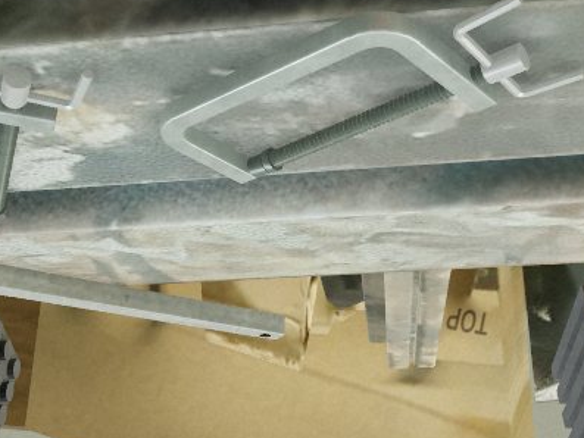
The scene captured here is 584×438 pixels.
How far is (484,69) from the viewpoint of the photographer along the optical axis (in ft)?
0.834

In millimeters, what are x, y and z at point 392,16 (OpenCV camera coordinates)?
(30, -60, 236)

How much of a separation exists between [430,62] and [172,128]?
9.4 cm

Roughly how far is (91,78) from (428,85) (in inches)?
4.37

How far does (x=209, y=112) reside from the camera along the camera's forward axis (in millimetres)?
276

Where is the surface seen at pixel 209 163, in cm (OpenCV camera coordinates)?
(-3.1, -2.1, 30.9)

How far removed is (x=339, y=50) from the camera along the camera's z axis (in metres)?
0.243

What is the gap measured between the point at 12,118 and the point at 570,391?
0.218 meters

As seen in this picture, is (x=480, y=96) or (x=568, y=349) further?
(x=480, y=96)

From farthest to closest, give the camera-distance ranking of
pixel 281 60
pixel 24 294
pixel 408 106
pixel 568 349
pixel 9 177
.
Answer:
pixel 24 294 > pixel 9 177 > pixel 408 106 > pixel 281 60 > pixel 568 349

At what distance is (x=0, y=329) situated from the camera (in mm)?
124

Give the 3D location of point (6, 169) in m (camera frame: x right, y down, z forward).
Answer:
(-0.111, -0.019, 0.318)

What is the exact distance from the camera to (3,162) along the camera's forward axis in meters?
0.312

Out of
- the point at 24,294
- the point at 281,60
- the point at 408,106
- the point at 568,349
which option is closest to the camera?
the point at 568,349

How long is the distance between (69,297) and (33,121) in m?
0.177

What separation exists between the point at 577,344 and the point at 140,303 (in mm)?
365

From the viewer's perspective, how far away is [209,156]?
0.304 meters

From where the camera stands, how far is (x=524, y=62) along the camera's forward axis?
0.818 ft

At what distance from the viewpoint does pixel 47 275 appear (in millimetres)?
438

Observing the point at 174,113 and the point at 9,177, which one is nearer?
the point at 174,113

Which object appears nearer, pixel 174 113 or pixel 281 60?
pixel 281 60

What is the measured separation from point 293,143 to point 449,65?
0.076 m

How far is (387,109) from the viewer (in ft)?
0.914
